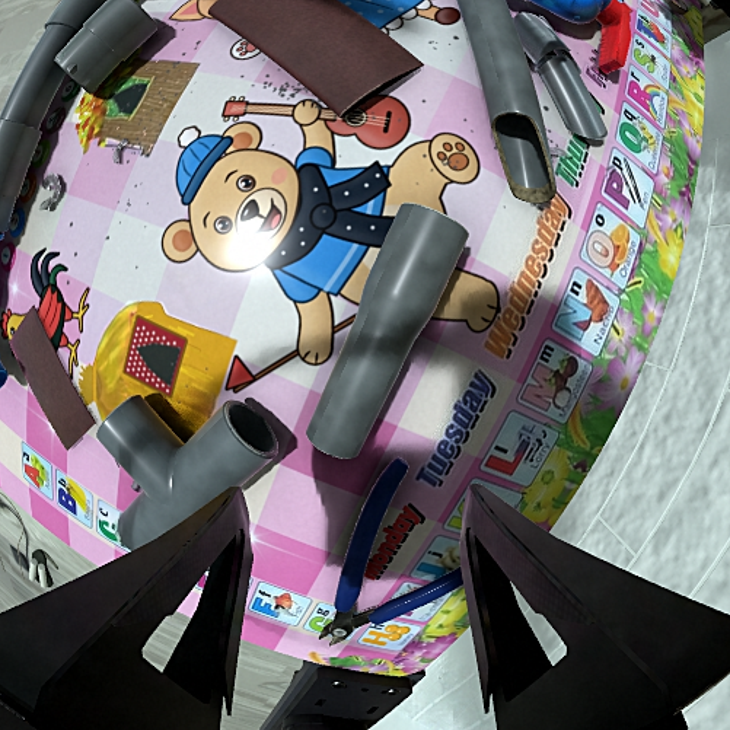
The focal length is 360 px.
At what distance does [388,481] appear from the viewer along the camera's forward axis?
0.14 metres

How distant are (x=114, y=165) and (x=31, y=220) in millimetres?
62

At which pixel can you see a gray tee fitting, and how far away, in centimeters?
(142, 455), 11.5 centimeters

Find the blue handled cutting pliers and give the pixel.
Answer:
[354, 566]

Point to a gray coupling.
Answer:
(120,40)

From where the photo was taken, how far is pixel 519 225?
12.6cm

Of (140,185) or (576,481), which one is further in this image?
(576,481)

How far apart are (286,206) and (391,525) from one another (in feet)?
0.46

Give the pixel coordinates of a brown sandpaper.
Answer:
(319,51)

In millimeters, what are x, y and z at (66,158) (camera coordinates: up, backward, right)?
(102, -113, -148)

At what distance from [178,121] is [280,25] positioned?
2.35 inches

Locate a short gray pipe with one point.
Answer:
(395, 302)

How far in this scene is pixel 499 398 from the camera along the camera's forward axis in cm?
14.0

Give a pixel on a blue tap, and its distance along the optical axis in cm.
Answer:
[550, 2], 8.5 cm

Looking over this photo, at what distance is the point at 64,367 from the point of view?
0.13 meters

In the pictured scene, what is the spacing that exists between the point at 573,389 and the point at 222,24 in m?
0.23

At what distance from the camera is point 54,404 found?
135 mm

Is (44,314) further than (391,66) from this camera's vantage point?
Yes

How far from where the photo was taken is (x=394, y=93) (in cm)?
11.4

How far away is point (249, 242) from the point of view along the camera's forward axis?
12.6 cm

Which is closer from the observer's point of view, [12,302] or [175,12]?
[175,12]

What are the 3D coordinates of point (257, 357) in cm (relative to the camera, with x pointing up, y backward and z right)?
(0.3, -13.5, -4.2)

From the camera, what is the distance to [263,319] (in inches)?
5.20
